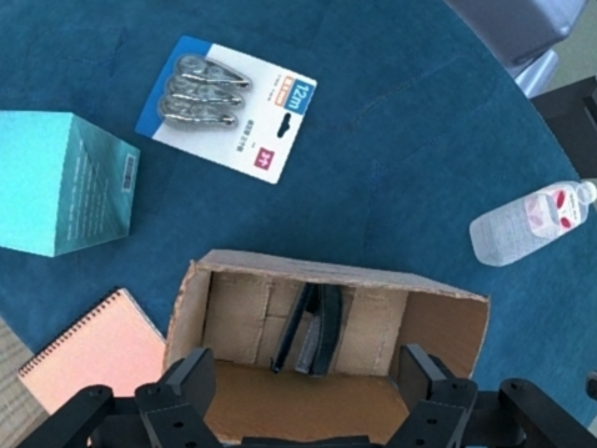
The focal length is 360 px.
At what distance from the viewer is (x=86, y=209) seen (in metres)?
0.247

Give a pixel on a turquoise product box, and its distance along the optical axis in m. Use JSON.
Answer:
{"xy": [39, 161], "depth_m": 0.198}

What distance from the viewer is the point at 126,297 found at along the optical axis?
0.347 metres

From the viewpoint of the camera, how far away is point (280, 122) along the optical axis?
0.368 m

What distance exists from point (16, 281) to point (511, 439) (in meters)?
0.473

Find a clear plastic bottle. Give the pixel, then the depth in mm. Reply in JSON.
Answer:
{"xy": [508, 241], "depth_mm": 349}

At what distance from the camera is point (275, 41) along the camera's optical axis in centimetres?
36.8

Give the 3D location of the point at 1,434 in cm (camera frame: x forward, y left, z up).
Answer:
(57.2, 74.1, -51.1)

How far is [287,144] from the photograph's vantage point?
369 millimetres

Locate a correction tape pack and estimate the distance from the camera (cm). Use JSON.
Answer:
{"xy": [222, 104], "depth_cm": 34.4}

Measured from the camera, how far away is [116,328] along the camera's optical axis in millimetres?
346

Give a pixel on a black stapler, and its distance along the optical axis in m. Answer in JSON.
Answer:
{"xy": [317, 365], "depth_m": 0.350}

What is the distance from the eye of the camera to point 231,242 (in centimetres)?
36.9

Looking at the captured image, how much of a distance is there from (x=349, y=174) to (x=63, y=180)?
10.90 inches

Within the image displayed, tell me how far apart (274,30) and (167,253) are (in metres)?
0.271

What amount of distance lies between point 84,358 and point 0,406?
0.683m

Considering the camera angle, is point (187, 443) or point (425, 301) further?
point (425, 301)

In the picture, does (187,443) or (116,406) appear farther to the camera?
(116,406)

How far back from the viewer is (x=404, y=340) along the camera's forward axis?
375 mm

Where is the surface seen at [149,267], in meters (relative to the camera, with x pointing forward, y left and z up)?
(0.359, 0.158, -0.045)

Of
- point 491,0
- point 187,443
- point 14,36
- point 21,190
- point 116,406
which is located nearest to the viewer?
point 187,443
